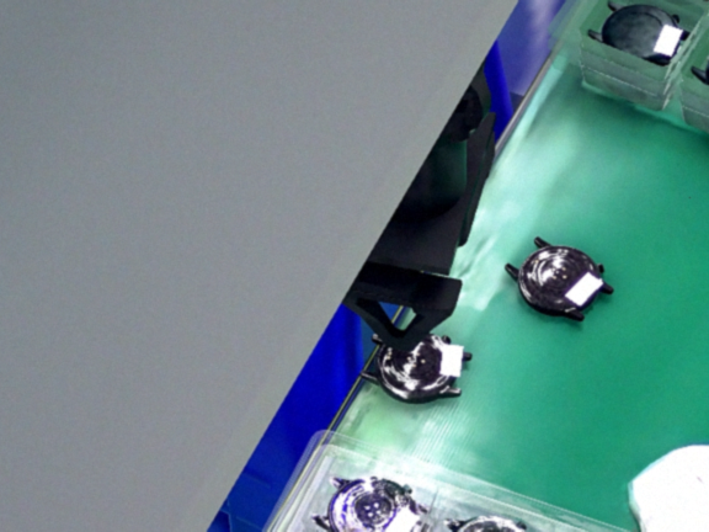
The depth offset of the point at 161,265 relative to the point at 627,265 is -96 centimeters.
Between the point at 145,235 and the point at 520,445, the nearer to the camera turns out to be the point at 145,235.
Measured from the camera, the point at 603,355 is 202 centimeters away.
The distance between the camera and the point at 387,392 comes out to 200 centimeters.
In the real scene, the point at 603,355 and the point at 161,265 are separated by 95 centimeters, point to point.
